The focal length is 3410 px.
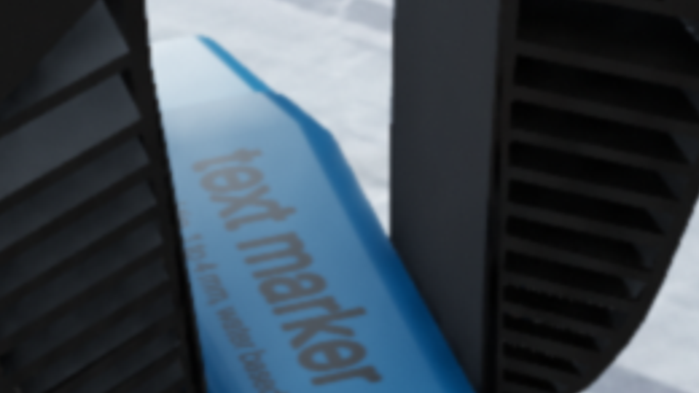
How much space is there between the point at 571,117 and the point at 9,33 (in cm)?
5.1

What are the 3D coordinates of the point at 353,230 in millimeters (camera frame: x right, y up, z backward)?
(0, -3, -305)

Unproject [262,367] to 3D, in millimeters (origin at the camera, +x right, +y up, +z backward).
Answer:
(-7, -14, -287)

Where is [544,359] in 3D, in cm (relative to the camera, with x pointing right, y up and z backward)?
(1.6, -1.4, -28.6)

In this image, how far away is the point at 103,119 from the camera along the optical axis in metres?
0.263

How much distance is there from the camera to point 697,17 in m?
0.272

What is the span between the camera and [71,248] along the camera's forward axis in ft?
0.870

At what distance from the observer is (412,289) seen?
298 mm

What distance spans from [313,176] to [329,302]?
2.1 centimetres

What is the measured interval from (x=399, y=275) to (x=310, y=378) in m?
0.018

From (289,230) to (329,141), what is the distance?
1.7 cm

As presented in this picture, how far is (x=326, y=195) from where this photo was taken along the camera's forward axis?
0.310 metres

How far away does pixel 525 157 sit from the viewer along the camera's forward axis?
277mm

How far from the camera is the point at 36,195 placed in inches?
10.49

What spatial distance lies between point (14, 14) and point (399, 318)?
2.14 inches

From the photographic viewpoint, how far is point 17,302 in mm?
269

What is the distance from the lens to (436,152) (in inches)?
11.32

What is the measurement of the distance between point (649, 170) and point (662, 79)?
0.041ft
